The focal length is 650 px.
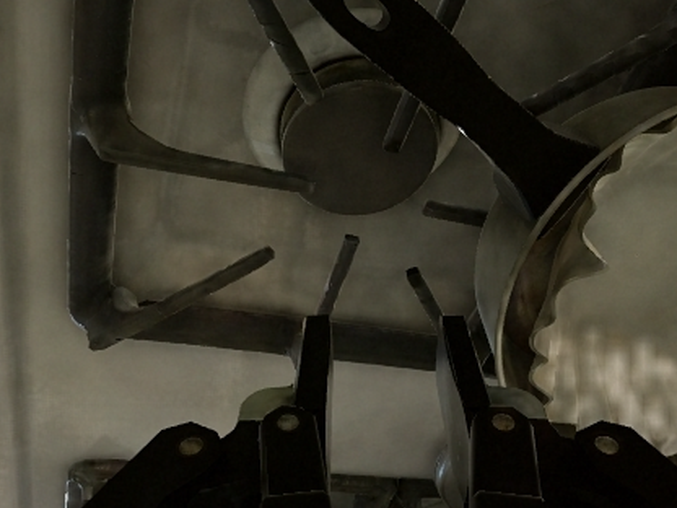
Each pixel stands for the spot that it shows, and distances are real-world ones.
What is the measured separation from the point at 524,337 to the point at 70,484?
1.055 ft

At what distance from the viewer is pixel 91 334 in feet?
1.03

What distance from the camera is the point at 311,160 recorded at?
0.28m

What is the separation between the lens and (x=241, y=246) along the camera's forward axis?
352mm

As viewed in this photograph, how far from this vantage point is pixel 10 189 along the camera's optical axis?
0.28 metres

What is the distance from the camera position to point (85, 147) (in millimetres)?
255

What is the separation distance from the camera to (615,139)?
0.21 meters

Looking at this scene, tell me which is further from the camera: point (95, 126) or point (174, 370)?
point (174, 370)

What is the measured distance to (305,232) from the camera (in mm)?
350

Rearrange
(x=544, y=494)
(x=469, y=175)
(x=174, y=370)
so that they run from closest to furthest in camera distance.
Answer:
(x=544, y=494) < (x=469, y=175) < (x=174, y=370)

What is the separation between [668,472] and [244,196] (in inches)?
9.75

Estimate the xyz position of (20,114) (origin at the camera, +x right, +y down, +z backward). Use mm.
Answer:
(-124, -54, -255)

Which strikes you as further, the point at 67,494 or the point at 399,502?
the point at 399,502

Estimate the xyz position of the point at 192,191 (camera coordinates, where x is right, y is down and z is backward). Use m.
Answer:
(-0.072, -0.031, -0.324)

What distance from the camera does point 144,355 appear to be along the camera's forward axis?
36.5 cm

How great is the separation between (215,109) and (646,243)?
202 mm

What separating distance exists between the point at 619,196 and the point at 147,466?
226mm

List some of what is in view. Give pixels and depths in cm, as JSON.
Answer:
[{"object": "burner grate", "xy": [90, 189], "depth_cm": 26.9}]
